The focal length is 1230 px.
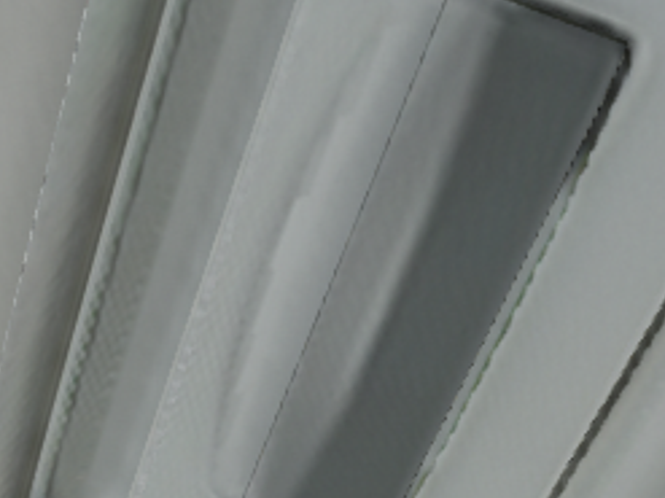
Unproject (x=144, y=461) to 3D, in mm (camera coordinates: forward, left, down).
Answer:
(267, 41, 46)

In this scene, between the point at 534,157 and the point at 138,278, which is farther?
the point at 138,278

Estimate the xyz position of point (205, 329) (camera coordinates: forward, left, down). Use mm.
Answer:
(246, 25, 16)

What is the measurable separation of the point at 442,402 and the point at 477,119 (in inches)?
2.28

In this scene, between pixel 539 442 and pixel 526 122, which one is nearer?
pixel 526 122

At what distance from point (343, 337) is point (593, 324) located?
0.046 metres

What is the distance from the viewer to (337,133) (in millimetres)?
221

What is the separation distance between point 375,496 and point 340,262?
0.180ft

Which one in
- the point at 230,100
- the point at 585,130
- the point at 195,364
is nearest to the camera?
the point at 585,130

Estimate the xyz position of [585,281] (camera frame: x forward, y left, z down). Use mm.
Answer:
(227, -46, 6)

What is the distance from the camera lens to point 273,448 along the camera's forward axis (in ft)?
0.821

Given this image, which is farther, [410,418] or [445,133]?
[410,418]

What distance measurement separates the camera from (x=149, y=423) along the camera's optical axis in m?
0.270

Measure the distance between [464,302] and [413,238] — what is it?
0.052ft

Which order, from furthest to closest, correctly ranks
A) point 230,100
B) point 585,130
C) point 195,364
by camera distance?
1. point 195,364
2. point 230,100
3. point 585,130

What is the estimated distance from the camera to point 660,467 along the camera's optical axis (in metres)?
0.252

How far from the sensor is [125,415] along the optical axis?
0.886 ft

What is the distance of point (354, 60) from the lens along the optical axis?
0.214m

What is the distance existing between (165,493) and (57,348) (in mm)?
42

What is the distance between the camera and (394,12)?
0.209 metres

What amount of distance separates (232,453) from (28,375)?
4.6 centimetres

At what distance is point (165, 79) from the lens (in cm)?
23.0

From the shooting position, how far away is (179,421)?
259mm
